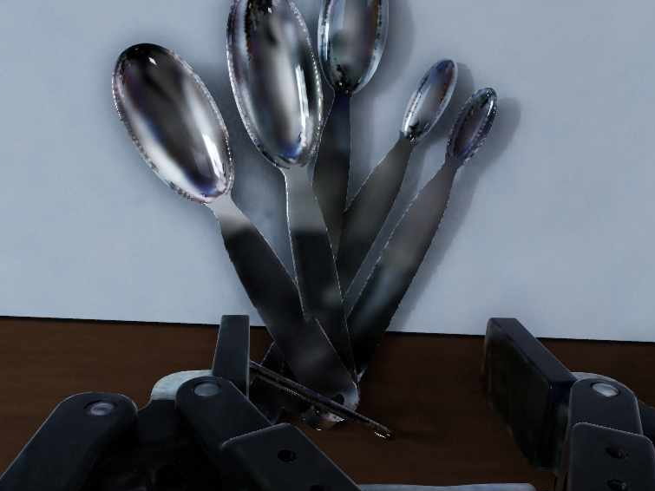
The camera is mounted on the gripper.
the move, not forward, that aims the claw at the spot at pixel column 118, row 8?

Left by 0.068 m / up by 0.087 m.

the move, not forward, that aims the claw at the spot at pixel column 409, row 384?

Right by 0.018 m / down by 0.023 m.

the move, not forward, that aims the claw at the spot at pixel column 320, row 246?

Left by 0.010 m / up by 0.021 m.

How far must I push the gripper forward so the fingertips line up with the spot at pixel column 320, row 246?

Roughly 0.020 m.

